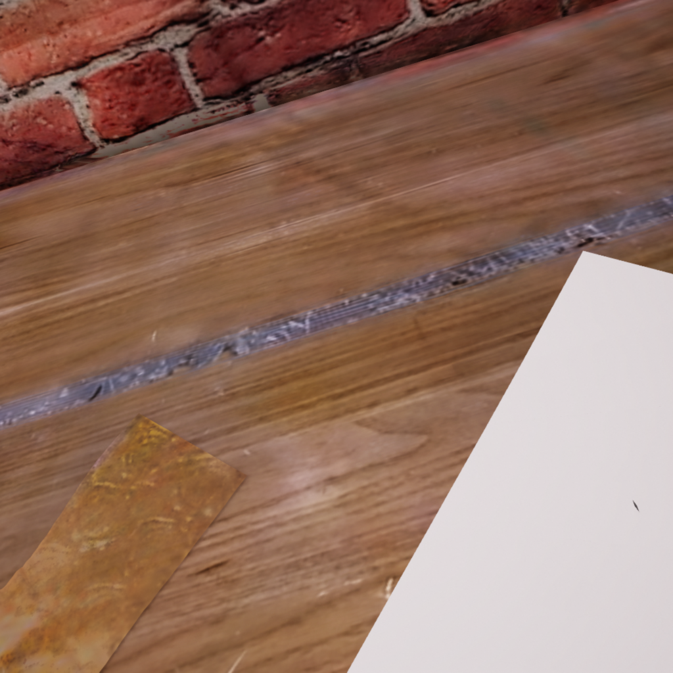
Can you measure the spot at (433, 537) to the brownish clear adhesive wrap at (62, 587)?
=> It comes to 0.201 metres.
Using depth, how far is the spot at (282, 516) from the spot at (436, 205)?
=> approx 0.236 metres
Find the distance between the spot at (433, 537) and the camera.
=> That's 0.209 metres.
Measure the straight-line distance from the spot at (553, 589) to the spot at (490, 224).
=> They're about 0.277 metres apart.
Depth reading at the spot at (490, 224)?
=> The camera is 0.425 metres from the spot at (490, 224).
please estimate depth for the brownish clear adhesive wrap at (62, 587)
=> It's 0.317 metres away.
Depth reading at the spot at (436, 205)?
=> The camera is 0.449 metres from the spot at (436, 205).
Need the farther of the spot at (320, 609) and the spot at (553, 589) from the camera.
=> It's the spot at (320, 609).
